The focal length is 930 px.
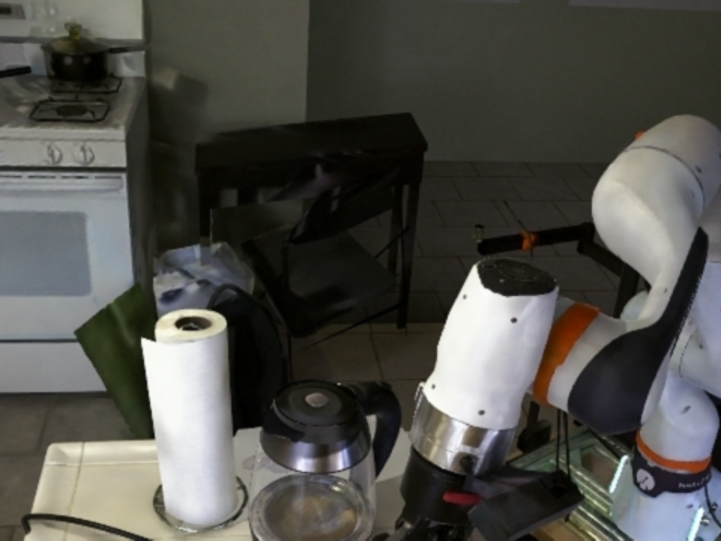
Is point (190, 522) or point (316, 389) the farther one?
point (190, 522)

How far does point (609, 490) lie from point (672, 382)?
284 mm

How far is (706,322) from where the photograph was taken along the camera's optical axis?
1.270 metres

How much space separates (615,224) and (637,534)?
71.0cm

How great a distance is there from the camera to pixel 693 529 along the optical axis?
56.64 inches

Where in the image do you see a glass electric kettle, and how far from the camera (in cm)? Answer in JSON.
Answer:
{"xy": [320, 493], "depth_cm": 108.3}

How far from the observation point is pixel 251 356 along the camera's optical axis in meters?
2.575

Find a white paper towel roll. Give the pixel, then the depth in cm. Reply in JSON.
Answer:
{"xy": [184, 420], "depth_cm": 117.5}

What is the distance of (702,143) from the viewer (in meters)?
0.997

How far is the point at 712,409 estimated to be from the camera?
1406mm

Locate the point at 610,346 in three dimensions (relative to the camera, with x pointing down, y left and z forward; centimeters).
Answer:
(6.5, -21.6, 80.2)

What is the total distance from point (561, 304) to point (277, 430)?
38.5cm

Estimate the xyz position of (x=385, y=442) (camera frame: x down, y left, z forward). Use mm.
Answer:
(226, -33, 1226)

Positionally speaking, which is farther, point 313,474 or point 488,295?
point 313,474

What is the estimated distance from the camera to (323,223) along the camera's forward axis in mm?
2777

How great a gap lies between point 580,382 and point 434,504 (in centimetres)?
16.5

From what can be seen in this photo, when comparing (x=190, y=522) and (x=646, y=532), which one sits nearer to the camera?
(x=190, y=522)

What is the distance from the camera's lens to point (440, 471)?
31.70 inches

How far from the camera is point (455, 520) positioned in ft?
2.691
